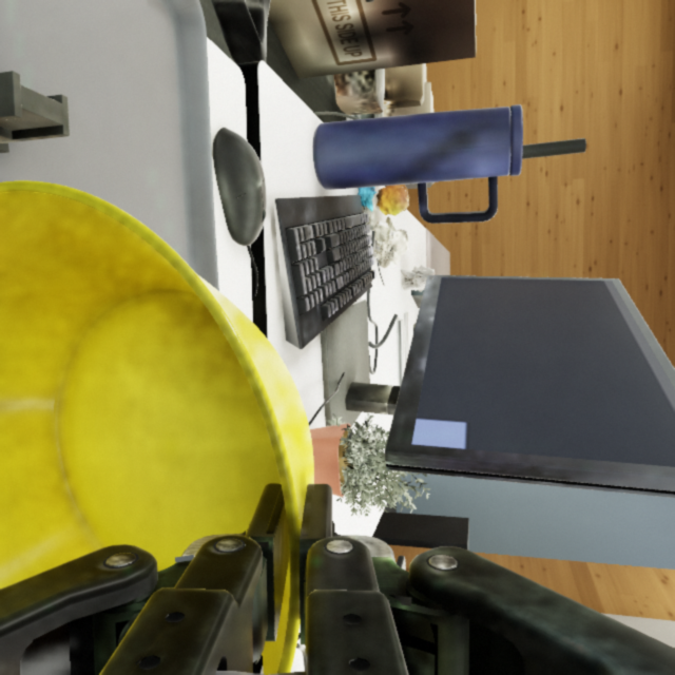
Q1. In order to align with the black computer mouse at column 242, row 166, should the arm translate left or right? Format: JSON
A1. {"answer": "left"}

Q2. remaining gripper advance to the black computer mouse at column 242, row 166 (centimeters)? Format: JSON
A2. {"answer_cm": 38.7}

